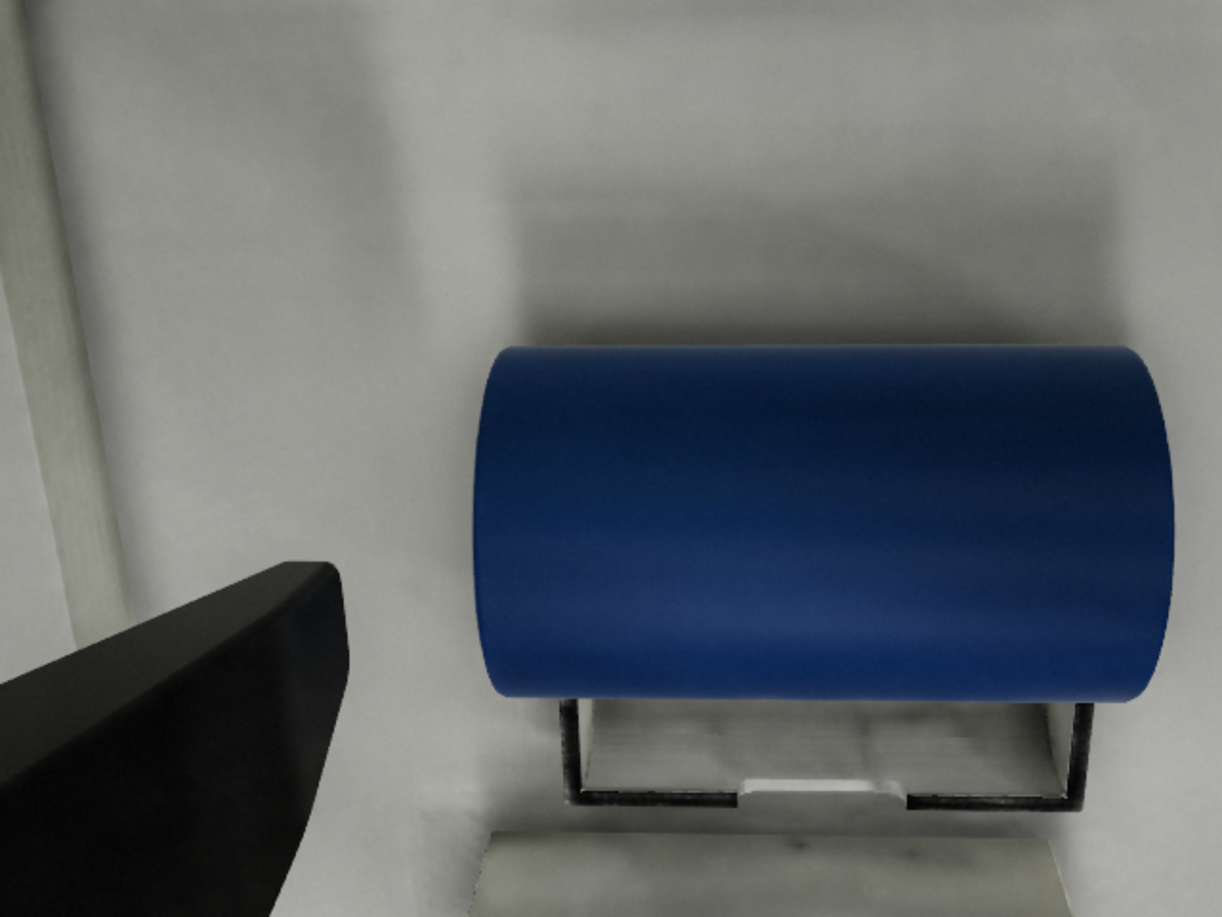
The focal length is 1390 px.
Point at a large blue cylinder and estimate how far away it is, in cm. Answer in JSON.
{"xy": [749, 562], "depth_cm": 11.5}
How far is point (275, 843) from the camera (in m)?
0.10
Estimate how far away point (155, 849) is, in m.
0.08
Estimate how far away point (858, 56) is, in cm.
13.1
